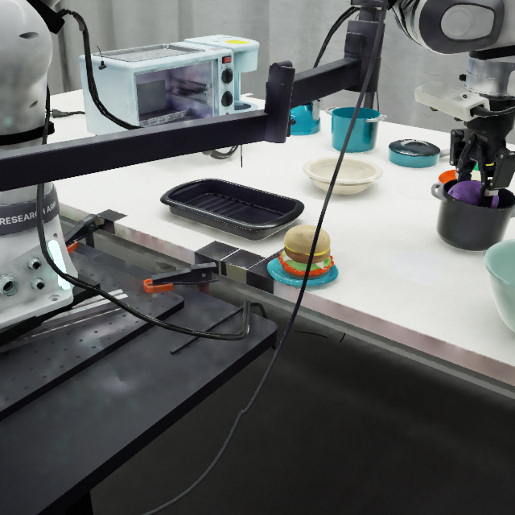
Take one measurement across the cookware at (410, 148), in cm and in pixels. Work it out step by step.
Real size ~ 10.9 cm
Edge pixels: (389, 148), (439, 148)
Size in pixels = 439 - 389 = 50 px
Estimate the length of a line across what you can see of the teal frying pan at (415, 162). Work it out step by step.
Real size ~ 10.8 cm
Edge pixels: (387, 157), (438, 158)
Size in pixels = sqrt((438 - 387)**2 + (158 - 157)**2) = 51 px
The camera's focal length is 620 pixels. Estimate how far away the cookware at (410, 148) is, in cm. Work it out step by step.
Depth = focal length * real size / size in pixels = 620 * 10.9 / 50 = 135.2 cm
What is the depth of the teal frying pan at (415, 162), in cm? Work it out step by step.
Depth = focal length * real size / size in pixels = 620 * 10.8 / 51 = 131.3 cm
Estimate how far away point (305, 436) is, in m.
1.71
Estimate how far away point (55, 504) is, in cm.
60.4
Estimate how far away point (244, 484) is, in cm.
155.4
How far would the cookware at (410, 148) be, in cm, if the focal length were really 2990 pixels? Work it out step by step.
Depth = focal length * real size / size in pixels = 2990 * 10.9 / 50 = 651.8 cm
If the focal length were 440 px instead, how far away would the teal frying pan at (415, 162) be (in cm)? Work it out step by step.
Depth = focal length * real size / size in pixels = 440 * 10.8 / 51 = 93.2 cm
